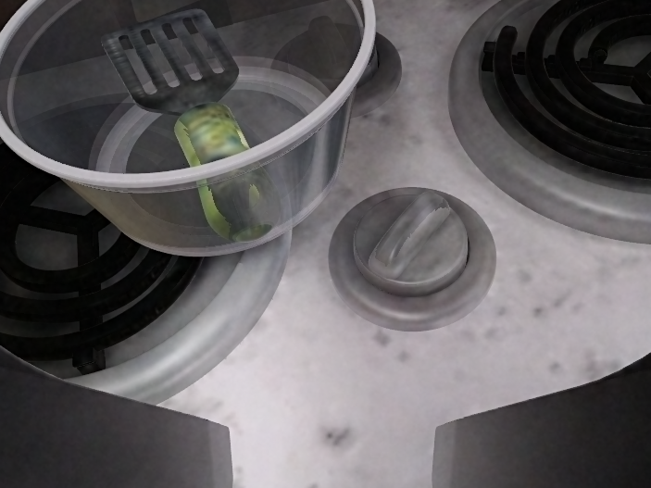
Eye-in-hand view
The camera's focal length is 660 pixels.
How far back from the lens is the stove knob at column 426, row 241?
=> I'd estimate 0.20 meters.
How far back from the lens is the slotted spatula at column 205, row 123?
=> I'd estimate 0.19 meters.
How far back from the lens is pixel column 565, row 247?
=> I'd estimate 0.21 meters.
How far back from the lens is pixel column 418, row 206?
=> I'd estimate 0.20 meters.
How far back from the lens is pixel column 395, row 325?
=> I'd estimate 0.20 meters.
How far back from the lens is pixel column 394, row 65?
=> I'd estimate 0.26 meters.
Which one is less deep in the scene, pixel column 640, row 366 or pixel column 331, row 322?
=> Pretty sure it's pixel column 640, row 366.
